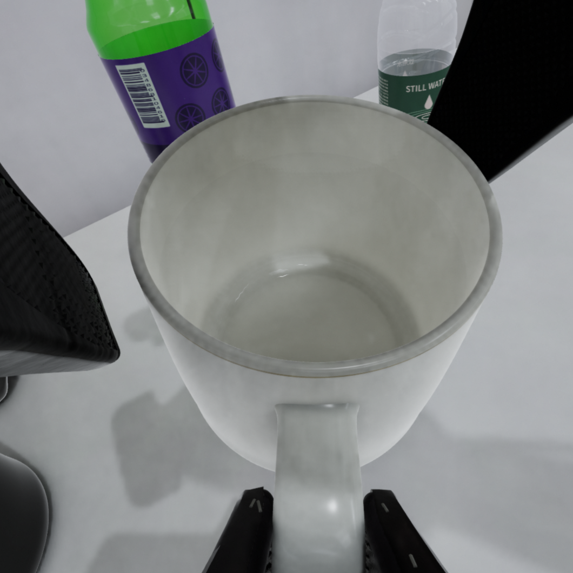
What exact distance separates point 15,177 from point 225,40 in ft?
0.723

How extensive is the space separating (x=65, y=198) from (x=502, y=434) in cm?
38.1

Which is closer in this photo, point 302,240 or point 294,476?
point 294,476

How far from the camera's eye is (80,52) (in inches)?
12.06

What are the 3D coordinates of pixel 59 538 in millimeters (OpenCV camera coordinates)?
(-109, 121, 199)

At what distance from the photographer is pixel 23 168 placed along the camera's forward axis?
330 millimetres

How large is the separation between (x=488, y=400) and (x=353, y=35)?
41.2 cm

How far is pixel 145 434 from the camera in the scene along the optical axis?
0.226m

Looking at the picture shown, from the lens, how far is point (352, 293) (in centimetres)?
17.2

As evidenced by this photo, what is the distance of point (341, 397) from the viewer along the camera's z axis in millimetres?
74

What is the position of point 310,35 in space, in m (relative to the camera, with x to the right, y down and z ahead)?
(0.026, -0.265, 0.401)

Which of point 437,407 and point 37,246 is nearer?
point 37,246

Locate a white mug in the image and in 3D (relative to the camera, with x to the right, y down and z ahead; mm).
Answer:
(263, 282), at (-10, -2, 176)

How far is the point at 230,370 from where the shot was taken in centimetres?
7.3

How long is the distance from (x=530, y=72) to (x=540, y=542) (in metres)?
0.177

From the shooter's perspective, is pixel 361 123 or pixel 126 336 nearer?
pixel 361 123

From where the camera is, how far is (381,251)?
0.510 feet

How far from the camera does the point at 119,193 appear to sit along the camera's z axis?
1.263ft
